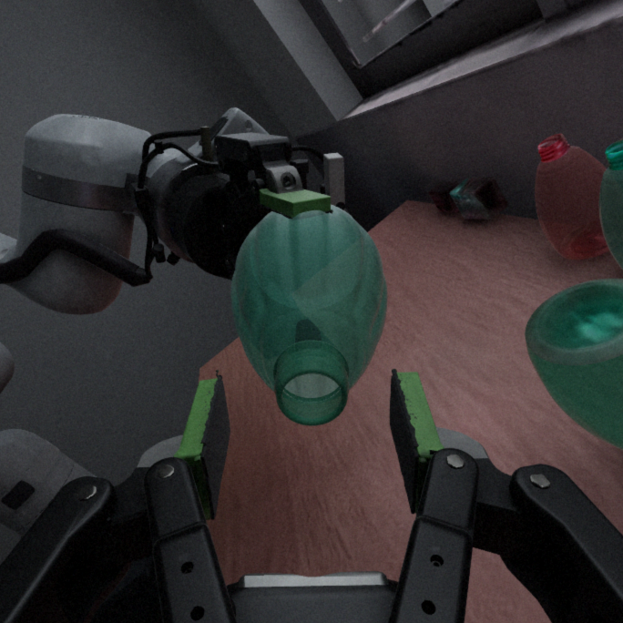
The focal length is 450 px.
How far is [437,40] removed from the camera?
0.803 metres

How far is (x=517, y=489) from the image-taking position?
107 mm

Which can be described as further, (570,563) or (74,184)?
(74,184)

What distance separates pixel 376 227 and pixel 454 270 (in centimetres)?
36.6

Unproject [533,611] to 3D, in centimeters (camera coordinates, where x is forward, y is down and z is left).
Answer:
(30.4, 19.7, -14.5)

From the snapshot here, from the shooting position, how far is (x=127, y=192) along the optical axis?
0.386 m

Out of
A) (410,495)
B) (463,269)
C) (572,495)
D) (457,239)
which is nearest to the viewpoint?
(572,495)

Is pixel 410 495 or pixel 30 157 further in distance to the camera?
pixel 30 157

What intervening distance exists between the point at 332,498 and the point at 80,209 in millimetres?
379

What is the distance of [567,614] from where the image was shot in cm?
10.3

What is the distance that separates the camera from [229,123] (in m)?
0.354

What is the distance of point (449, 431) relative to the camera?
13.0cm

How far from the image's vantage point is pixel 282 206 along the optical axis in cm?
22.6

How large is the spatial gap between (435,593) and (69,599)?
0.087 metres

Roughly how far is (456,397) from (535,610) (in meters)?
0.207

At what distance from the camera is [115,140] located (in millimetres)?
369

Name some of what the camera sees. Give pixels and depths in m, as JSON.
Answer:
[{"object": "small block", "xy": [473, 194], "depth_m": 0.697}, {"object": "teal empty bottle", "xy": [336, 308], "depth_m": 0.173}]

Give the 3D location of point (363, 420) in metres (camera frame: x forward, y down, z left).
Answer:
(0.548, 0.131, -0.063)
